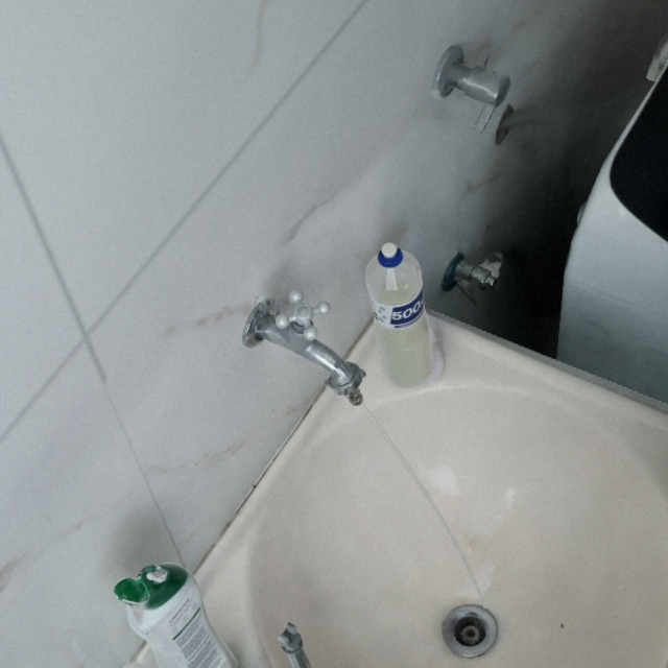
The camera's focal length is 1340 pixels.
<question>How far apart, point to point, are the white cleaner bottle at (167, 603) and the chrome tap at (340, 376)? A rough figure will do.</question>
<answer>1 ft.</answer>
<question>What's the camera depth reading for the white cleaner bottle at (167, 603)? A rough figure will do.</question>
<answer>4 ft.</answer>
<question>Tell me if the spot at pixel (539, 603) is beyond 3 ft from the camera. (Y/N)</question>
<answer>Y.</answer>
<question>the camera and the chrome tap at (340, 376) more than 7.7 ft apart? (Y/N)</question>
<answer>N.</answer>
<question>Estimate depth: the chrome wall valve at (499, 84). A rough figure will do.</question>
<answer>5 ft.</answer>
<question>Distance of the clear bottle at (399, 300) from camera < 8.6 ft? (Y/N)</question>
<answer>Y.</answer>
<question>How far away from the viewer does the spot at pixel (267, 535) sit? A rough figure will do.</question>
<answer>5 ft.</answer>
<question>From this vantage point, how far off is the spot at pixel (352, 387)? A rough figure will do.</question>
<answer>4 ft.</answer>
